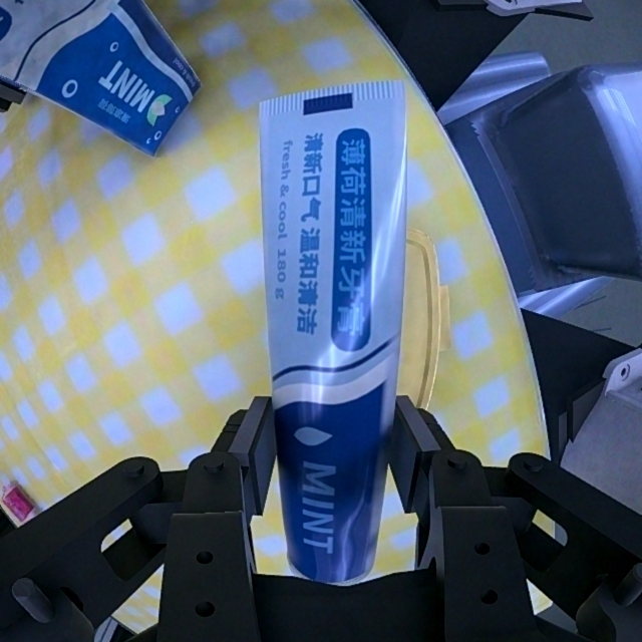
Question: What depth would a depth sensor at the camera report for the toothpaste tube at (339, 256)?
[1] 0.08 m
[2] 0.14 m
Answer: [1]

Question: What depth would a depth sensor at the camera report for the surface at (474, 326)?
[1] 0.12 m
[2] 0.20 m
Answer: [2]

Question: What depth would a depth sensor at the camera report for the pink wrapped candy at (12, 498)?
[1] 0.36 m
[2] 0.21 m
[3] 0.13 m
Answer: [2]

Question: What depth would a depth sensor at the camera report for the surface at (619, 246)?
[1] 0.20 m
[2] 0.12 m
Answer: [1]

